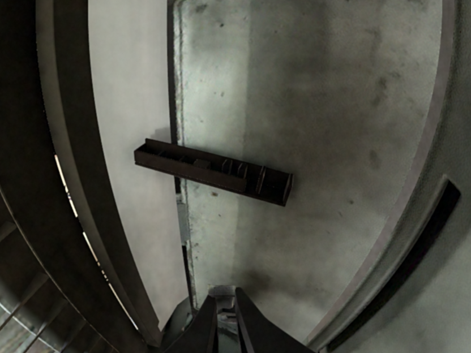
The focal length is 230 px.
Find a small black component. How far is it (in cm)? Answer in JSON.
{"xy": [280, 181], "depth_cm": 8.6}
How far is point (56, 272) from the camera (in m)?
0.07
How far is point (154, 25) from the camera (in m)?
0.08
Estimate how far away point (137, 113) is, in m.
0.10
